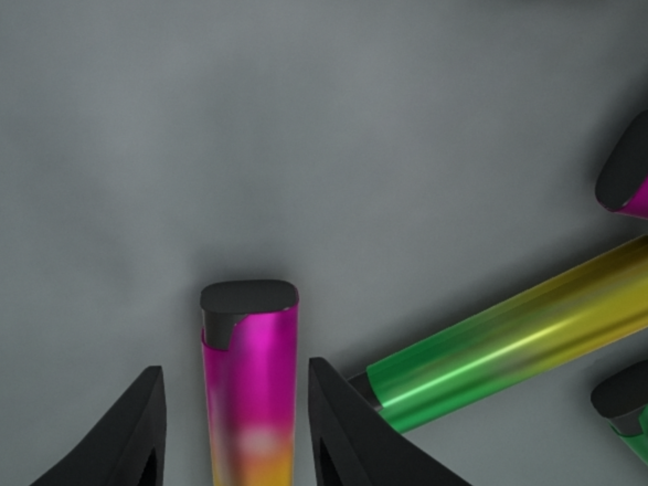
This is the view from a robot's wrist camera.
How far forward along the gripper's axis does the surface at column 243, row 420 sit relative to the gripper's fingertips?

Roughly 0.8 centimeters.

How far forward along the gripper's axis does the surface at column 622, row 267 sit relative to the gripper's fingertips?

Roughly 0.6 centimeters.

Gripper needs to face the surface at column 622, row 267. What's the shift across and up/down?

8.1 centimeters to the right, then 2.2 centimeters up.

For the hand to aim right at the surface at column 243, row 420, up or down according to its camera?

Down.

